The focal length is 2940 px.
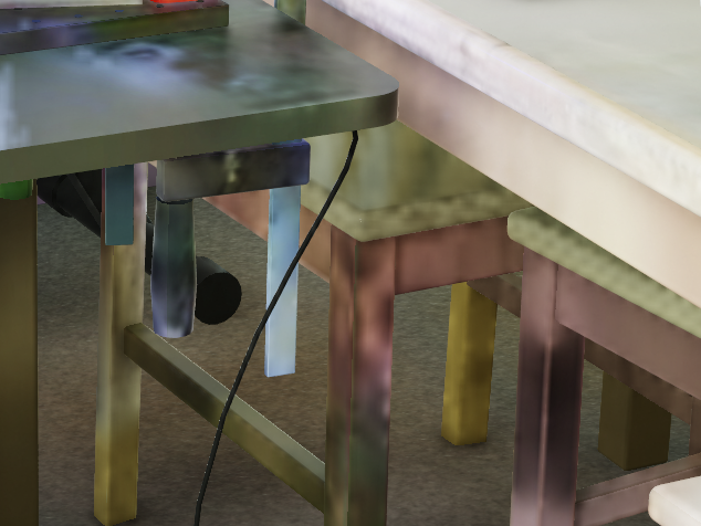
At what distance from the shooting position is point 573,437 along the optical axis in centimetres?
227.9

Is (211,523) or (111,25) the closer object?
(111,25)

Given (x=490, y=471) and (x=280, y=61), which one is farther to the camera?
(x=490, y=471)

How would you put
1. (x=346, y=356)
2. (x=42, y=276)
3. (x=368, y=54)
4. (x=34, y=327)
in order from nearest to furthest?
(x=368, y=54), (x=346, y=356), (x=34, y=327), (x=42, y=276)

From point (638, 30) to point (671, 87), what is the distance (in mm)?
100

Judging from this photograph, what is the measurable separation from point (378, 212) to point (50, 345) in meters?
0.943

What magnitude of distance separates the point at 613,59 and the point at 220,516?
1.231 metres

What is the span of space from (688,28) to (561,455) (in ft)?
2.317

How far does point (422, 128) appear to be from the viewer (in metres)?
1.741

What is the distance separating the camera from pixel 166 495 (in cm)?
276.2

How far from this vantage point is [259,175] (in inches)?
69.06

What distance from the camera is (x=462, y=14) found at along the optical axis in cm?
163.8

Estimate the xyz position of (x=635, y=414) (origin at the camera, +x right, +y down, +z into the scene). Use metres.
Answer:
(0.273, 0.146, 2.820)

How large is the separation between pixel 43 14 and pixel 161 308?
206 millimetres

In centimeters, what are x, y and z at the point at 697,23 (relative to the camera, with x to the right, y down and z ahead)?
(19.3, -13.4, 163.8)

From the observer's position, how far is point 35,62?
5.298ft

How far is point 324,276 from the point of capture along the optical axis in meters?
2.282

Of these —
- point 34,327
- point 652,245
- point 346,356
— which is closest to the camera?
point 652,245

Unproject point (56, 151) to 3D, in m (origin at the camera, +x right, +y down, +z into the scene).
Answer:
(-0.149, -0.057, 1.497)

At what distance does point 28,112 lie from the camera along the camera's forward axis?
60.52 inches

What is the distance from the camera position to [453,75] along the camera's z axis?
1624 millimetres

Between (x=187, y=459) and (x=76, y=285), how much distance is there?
0.452m
